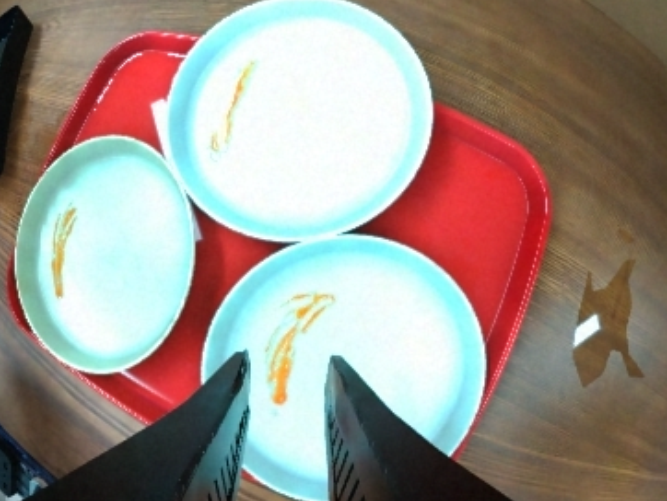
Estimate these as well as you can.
The estimated depth of the white plate located at (74, 238) from the camera is 0.22 m.
Pixel (446, 139) appears at a camera distance of 0.24 m.
The depth of pixel (48, 452) is 0.20 m.
Pixel (470, 457) sits 0.22 m from the camera.
